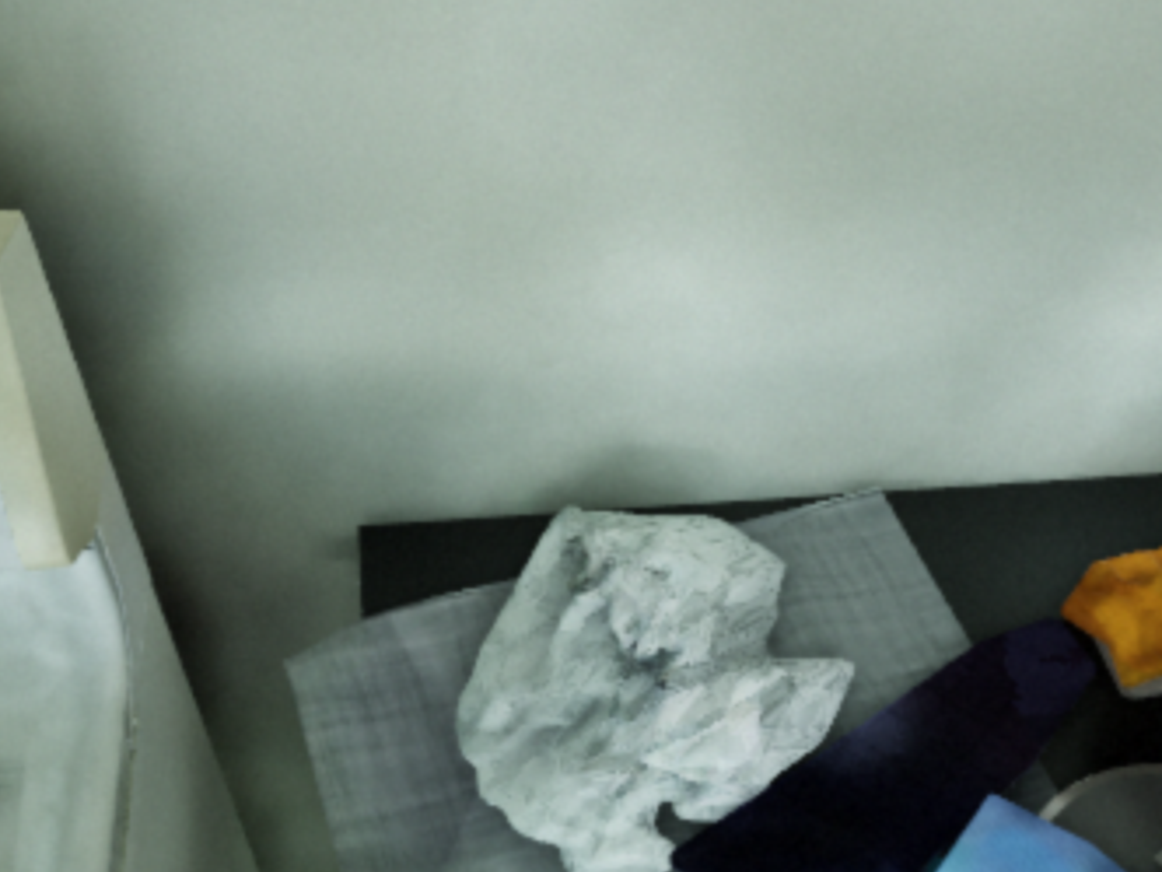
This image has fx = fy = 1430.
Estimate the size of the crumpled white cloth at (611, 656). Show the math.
True size ≈ 22.3 cm
Edge pixels: (525, 570), (752, 798)
Apparent size = √((752 − 525)² + (798 − 570)²) = 322 px
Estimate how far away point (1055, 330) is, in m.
0.957
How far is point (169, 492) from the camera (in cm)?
102.4
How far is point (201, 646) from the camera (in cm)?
119.1
